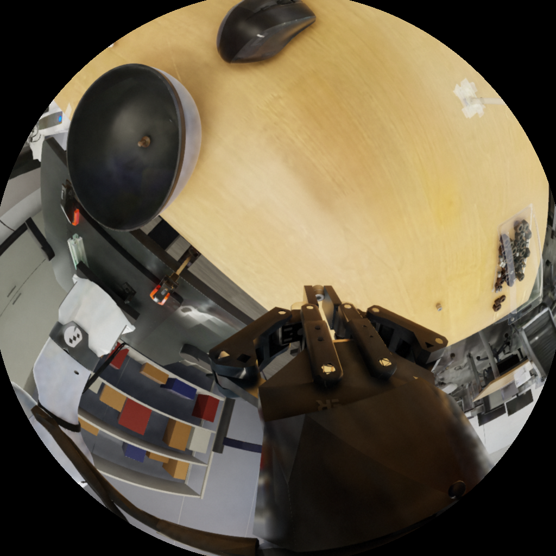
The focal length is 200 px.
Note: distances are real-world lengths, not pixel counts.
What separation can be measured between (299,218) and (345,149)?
9.6 centimetres

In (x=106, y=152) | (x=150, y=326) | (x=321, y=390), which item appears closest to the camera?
(x=321, y=390)

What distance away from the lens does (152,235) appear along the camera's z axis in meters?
0.555

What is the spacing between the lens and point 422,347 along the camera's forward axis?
7.9 centimetres

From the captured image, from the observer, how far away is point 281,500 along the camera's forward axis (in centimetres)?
2.4

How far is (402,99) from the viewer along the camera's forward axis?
0.360 feet

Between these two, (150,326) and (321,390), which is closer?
(321,390)

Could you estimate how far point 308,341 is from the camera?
0.288ft

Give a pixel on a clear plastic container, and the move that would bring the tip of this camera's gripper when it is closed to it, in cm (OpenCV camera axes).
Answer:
(495, 294), offset (41.4, 1.8, 5.8)

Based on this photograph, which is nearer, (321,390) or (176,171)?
(321,390)

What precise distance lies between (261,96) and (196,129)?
0.076 m

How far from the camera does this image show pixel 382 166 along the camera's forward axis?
0.166 m

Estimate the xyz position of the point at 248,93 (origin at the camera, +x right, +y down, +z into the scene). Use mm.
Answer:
(-29, -183, 134)

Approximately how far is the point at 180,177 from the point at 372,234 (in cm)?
21.8

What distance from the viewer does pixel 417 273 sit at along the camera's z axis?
0.809ft

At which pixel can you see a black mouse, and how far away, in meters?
[254,55], 0.093 meters

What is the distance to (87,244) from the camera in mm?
243

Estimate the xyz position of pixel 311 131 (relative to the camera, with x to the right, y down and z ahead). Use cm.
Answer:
(3.3, -14.5, 15.7)

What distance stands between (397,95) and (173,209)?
30.4 cm
